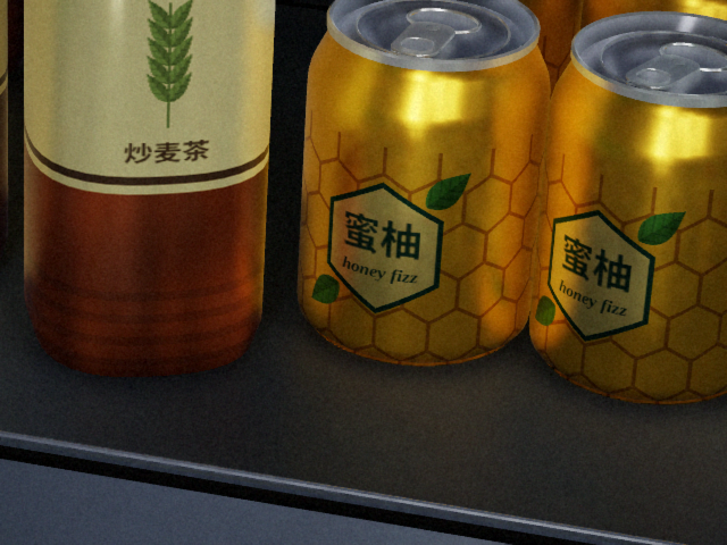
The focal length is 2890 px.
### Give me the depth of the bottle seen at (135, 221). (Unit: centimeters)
The bottle seen at (135, 221) sits 74.7 centimetres from the camera.

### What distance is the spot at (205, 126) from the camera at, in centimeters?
In camera coordinates, the spot at (205, 126) has a depth of 73.9 centimetres.

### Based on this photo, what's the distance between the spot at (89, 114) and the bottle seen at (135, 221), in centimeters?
The spot at (89, 114) and the bottle seen at (135, 221) sit about 3.2 centimetres from each other.

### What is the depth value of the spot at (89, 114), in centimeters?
The photo places the spot at (89, 114) at a depth of 73.3 centimetres.

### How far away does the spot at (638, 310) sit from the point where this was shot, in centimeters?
The photo places the spot at (638, 310) at a depth of 75.8 centimetres.

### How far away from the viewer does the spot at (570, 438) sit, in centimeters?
The spot at (570, 438) has a depth from the camera of 75.6 centimetres.

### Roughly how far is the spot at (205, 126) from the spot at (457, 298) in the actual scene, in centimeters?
The distance of the spot at (205, 126) from the spot at (457, 298) is about 8.7 centimetres.

